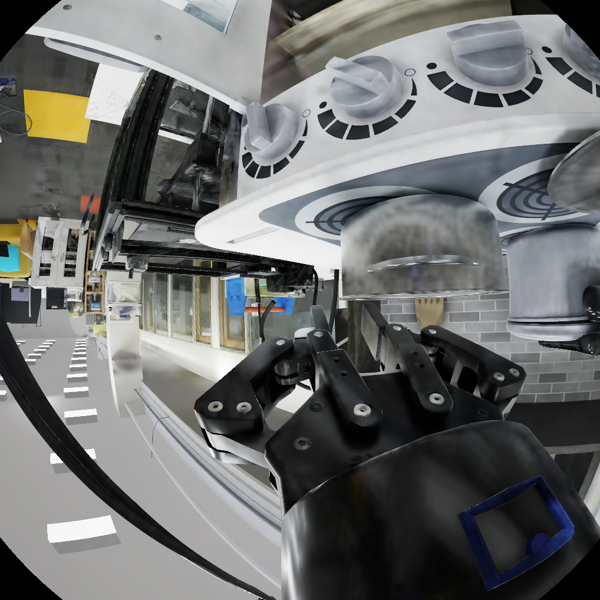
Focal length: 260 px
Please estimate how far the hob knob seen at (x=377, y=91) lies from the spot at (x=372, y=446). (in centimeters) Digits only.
14.5
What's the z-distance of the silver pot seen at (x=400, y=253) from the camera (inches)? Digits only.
4.9
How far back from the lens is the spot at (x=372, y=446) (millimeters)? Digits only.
66
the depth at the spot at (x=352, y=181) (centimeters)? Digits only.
12.0
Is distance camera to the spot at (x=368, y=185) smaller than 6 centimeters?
No.
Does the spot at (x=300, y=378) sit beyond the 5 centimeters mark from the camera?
Yes.
